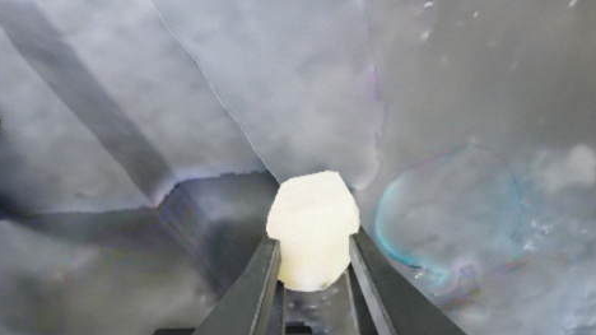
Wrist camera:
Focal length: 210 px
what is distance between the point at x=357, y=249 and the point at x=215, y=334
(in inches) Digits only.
1.9
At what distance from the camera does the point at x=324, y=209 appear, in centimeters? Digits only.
8.0
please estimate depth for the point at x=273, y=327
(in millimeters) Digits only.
78
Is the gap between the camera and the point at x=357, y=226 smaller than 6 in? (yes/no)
yes
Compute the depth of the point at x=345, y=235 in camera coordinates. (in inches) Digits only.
3.1
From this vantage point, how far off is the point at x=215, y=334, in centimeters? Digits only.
4.7
